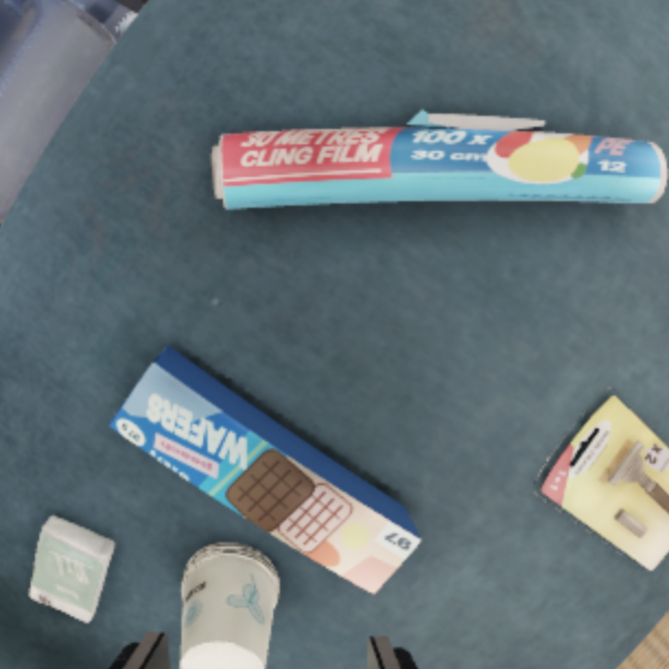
Give me the depth of the white paper cup at pixel [217, 591]. In cm, please. Digits only. 33.0
Checking: how far is the yellow razor package at pixel [663, 501] from my camera right now? In cm, please. Digits only. 40.1
When you look at this picture and think about how far things are from the camera, which would you say is nearer, point [224, 147] or point [455, 466]? point [224, 147]
please estimate depth for point [224, 298]
In cm, please. Digits only. 35.0
